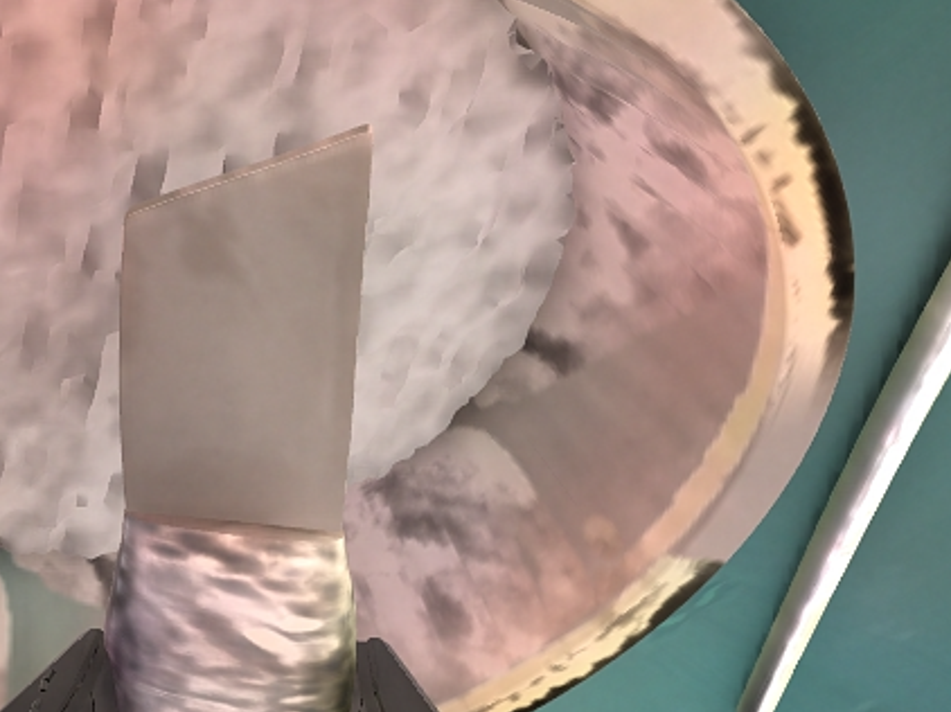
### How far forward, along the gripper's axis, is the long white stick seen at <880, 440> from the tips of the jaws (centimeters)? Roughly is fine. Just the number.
8

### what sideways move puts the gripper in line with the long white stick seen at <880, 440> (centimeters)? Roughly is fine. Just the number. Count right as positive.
9

